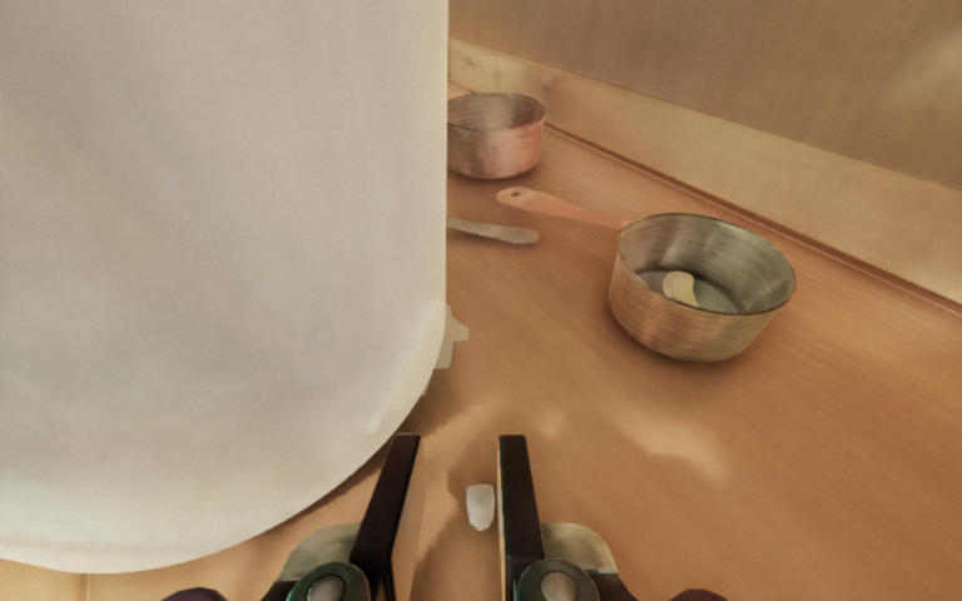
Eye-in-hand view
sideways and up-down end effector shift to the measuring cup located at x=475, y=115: Right: 0.1 centimetres; up: 12.3 centimetres
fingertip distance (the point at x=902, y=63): 22.5 centimetres
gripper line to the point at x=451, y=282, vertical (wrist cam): Up: 2.7 centimetres
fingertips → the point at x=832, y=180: 21.5 centimetres
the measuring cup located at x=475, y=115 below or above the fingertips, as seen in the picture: Above
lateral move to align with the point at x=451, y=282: Left: 0.8 centimetres
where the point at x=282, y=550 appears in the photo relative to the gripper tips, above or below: Below
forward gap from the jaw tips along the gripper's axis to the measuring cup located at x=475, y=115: 23.1 centimetres
